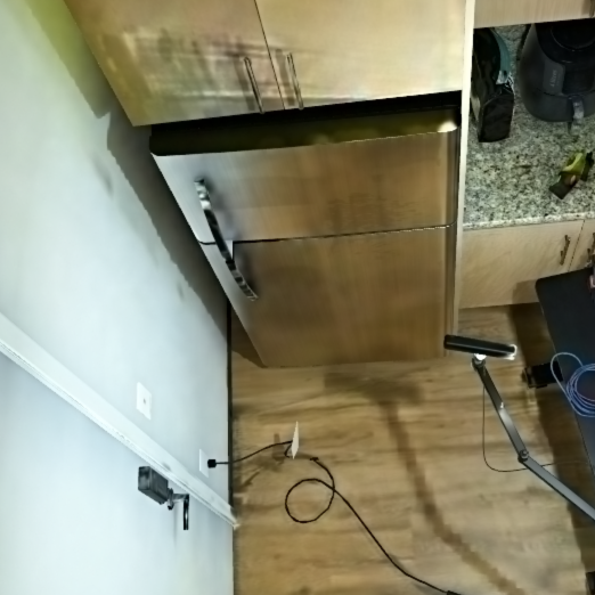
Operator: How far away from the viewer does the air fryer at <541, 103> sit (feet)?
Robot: About 9.8 ft
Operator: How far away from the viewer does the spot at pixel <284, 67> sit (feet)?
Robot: About 6.8 ft
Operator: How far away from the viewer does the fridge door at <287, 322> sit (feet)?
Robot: About 10.9 ft
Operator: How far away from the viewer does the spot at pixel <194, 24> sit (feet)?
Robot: About 6.4 ft
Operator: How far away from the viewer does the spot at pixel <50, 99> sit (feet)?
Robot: About 6.9 ft
